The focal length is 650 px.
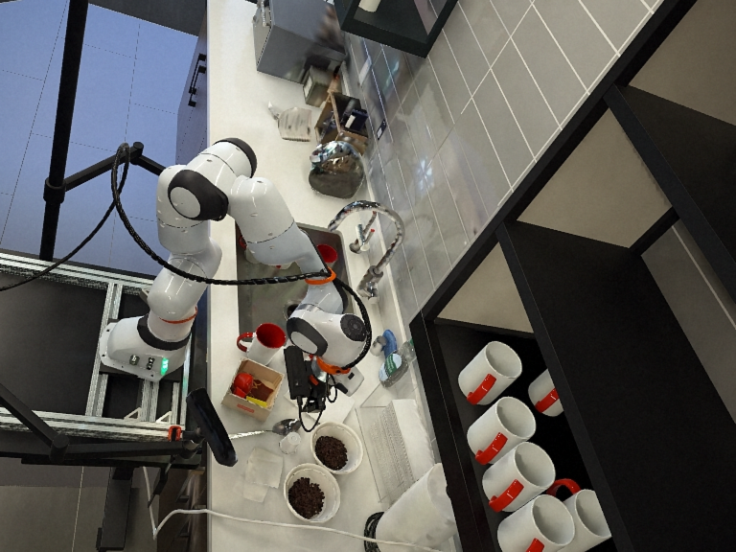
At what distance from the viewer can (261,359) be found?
185.8cm

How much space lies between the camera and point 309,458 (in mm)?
1763

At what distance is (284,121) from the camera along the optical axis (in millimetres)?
2727

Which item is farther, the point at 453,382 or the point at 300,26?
the point at 300,26

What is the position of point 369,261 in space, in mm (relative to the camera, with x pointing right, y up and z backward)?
(5, 55, -2388)

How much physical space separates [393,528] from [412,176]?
114.7 cm

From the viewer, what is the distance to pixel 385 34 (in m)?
2.171

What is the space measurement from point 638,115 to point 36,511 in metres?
2.217

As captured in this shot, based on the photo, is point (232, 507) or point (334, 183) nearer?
point (232, 507)

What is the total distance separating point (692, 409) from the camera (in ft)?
3.326

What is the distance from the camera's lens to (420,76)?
228.2cm

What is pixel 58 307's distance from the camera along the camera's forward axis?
1785 mm

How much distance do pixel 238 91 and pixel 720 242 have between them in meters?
2.324

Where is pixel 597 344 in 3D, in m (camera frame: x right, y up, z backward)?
(0.361, -0.108, -1.020)

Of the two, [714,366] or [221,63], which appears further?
[221,63]

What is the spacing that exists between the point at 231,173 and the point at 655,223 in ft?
2.692

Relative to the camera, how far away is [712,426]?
3.303ft
